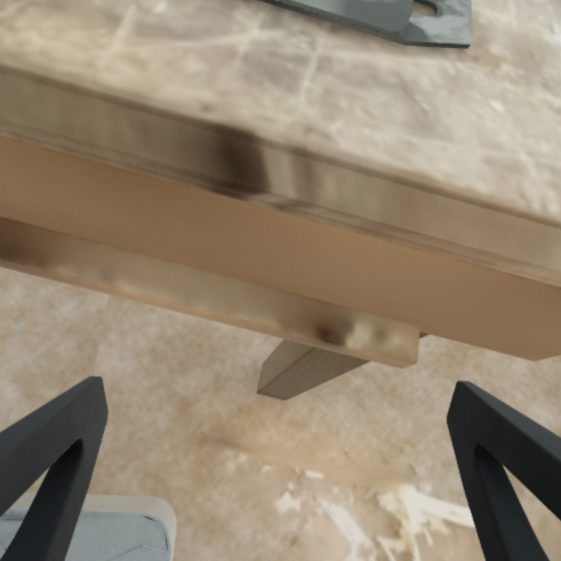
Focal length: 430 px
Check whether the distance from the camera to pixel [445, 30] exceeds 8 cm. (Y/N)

Y

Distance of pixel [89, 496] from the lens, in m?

0.767 m

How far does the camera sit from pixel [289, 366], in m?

0.634 m

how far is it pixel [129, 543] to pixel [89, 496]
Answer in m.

0.184 m

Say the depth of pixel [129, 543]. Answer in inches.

24.7 in

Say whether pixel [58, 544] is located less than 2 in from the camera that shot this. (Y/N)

N

